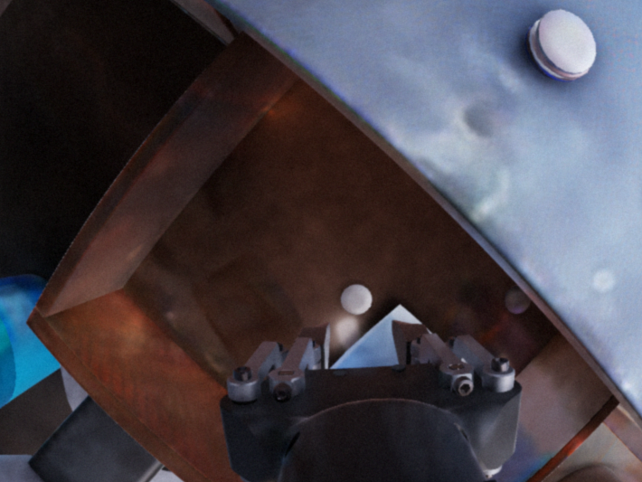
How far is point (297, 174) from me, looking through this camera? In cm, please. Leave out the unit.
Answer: 32.5
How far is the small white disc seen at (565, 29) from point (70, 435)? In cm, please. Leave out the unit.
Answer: 57.4
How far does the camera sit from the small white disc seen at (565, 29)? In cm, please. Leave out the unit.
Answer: 11.7
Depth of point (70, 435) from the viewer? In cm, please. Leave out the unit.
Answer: 40.3
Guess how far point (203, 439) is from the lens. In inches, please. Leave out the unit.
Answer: 10.5
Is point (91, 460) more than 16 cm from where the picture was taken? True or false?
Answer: true
